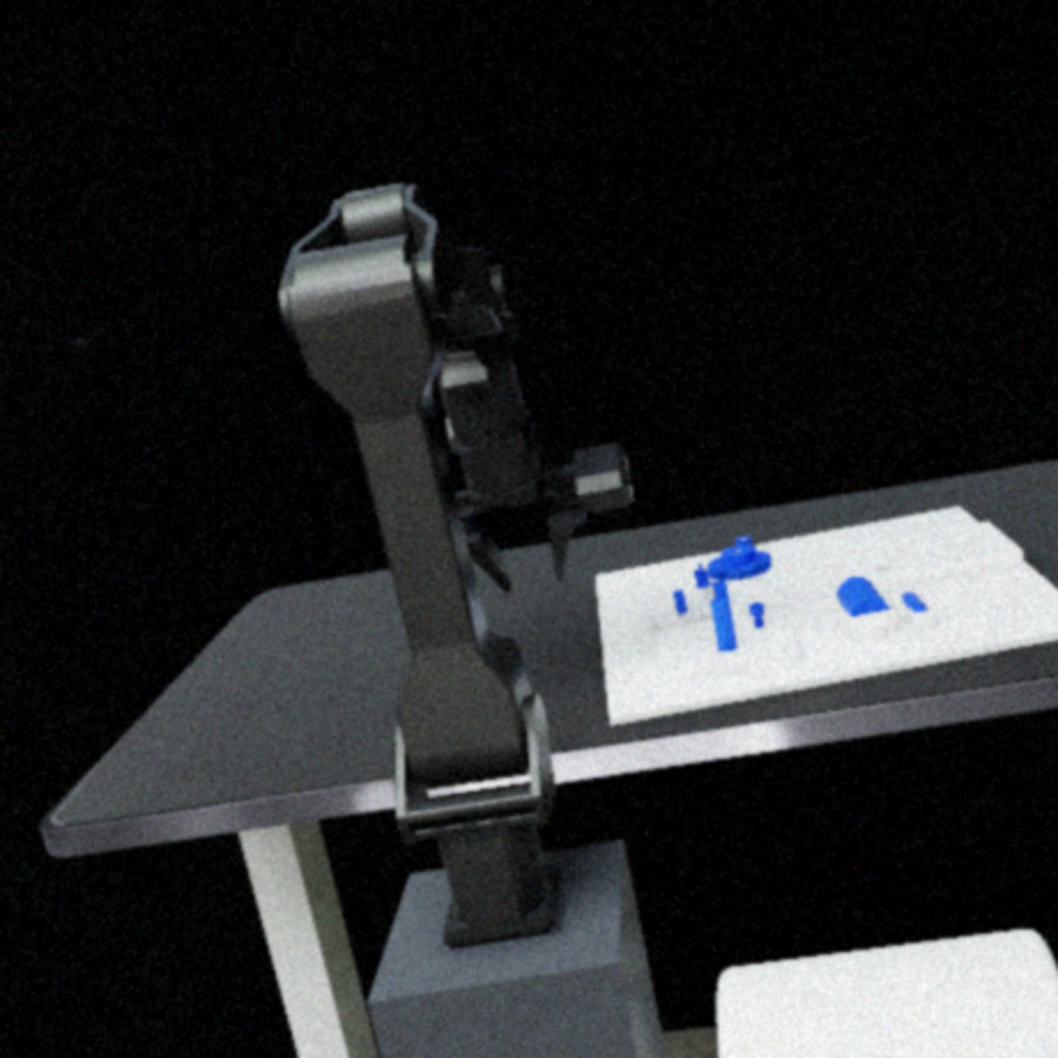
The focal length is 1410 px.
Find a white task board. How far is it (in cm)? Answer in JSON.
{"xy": [930, 555], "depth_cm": 127.8}
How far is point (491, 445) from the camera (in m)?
1.03
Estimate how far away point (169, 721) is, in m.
1.27
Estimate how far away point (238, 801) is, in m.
1.07
